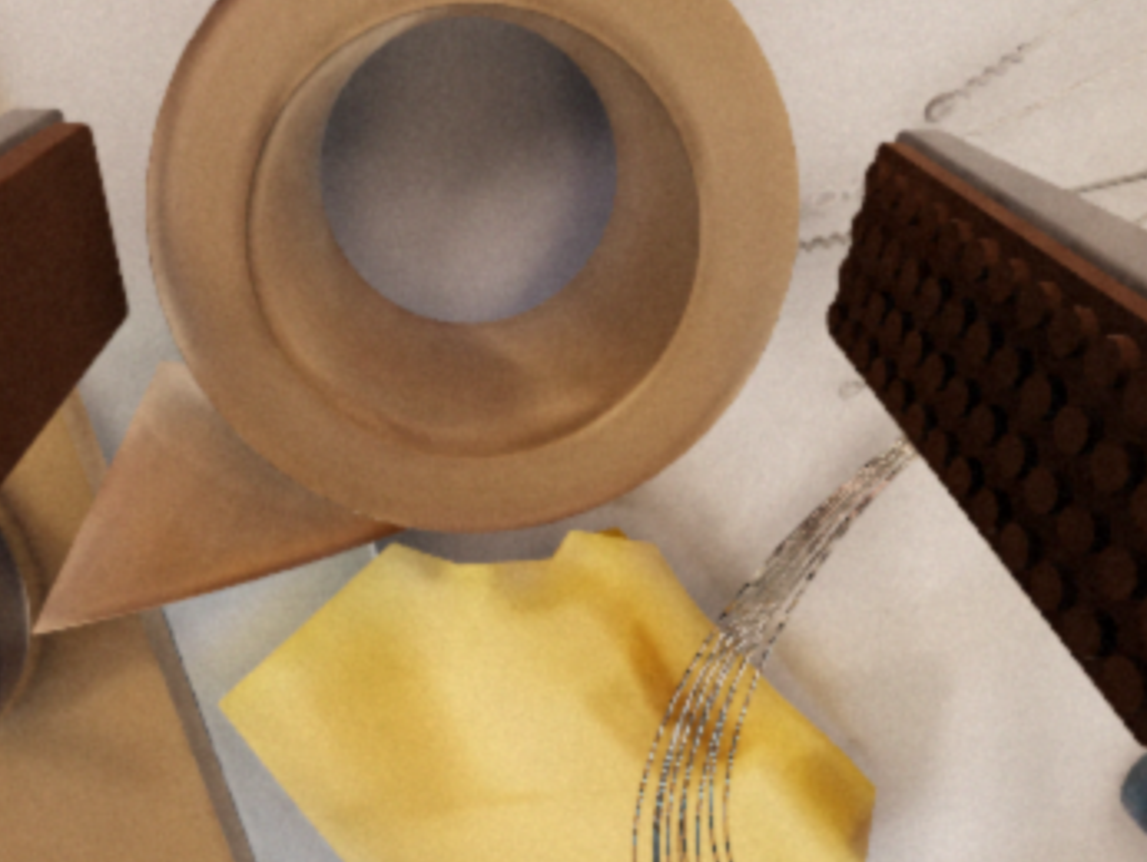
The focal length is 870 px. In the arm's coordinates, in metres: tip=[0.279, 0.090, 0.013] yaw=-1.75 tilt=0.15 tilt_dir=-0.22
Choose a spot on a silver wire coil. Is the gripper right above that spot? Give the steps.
Silver wire coil: pixel (870, 475)
Going straight down, the gripper lands at: (473, 157)
Error right in the picture ≈ 0.061 m
Error up in the picture ≈ -0.043 m
Picture right, in the arm's axes = (cos(yaw), sin(yaw)) = (cos(-1.75), sin(-1.75)) = (-0.178, -0.984)
Picture up, in the arm's axes = (-sin(yaw), cos(yaw)) = (0.984, -0.178)
Move = error right × picture right + error up × picture up = 0.061 × (-0.178, -0.984) + (-0.043) × (0.984, -0.178) = (-0.053, -0.052) m
New position = tip + move = (0.279, 0.090) + (-0.053, -0.052) = (0.226, 0.038) m
Distance to move = √((-0.053)² + (-0.052)²) = 0.074 m
Lined up (within 0.02 m)? 0.074 ≥ 0.02, so no
